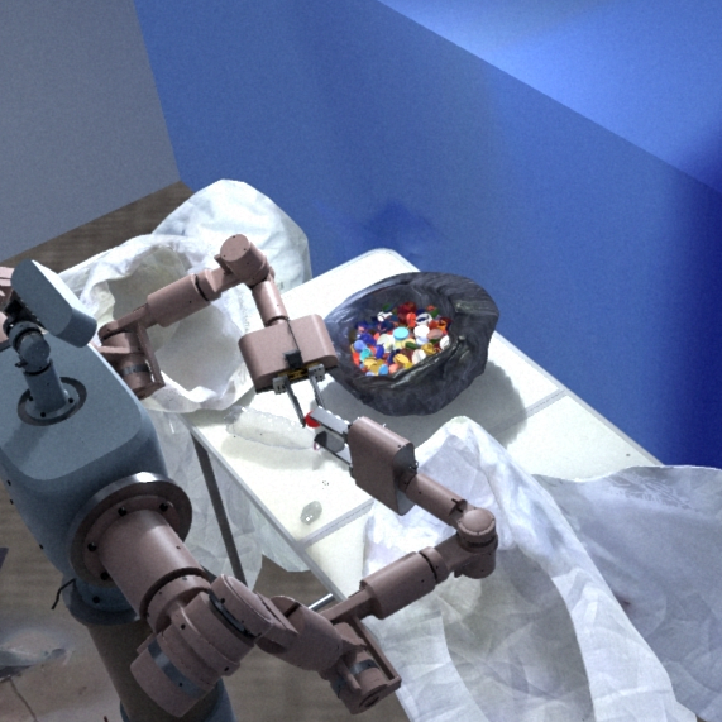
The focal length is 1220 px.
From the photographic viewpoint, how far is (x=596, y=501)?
1998 mm

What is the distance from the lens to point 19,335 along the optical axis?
150.0cm

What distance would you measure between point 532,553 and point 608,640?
19.8 centimetres

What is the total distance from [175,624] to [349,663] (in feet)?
1.201

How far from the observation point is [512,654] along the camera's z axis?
1870 millimetres

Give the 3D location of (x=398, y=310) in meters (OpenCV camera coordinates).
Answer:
(0.073, -0.098, 2.366)

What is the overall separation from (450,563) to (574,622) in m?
0.200

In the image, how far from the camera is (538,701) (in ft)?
5.918

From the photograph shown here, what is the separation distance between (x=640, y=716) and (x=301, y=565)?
64.50 inches

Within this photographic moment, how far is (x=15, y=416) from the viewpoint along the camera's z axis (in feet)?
5.155

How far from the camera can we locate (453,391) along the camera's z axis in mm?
2266

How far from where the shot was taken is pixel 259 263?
214.3 cm

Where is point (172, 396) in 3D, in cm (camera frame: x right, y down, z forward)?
(-36.0, 6.8, 234.1)

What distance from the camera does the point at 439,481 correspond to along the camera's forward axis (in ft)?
6.900

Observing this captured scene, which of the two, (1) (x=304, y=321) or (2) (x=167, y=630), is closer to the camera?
(2) (x=167, y=630)

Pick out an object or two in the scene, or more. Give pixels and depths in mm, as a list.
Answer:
- clear plastic bottle (249,428): 2259 mm

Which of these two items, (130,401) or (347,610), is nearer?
(130,401)

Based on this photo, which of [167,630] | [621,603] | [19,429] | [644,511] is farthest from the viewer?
[644,511]
